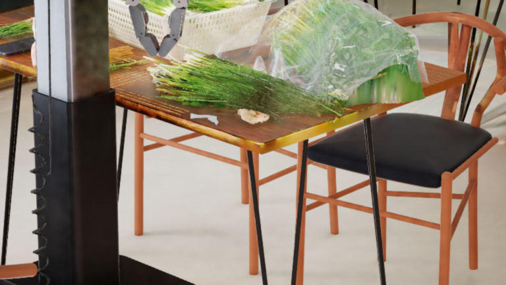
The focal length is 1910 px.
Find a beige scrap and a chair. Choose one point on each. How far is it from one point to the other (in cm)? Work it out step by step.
Beige scrap: pixel (252, 117), depth ≈ 417.0 cm
Chair: pixel (416, 144), depth ≈ 493.2 cm
Offset in the image plane ≈ 43.0 cm
Depth offset = 493.2 - 417.0 = 76.2 cm
Distance = √(offset in the image plane² + depth offset²) = √(43.0² + 76.2²) = 87.5 cm
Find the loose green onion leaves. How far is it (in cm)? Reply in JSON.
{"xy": [130, 63], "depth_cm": 457.4}
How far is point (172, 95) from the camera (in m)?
4.350
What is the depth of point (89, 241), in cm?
434.7
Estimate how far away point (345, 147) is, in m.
4.922
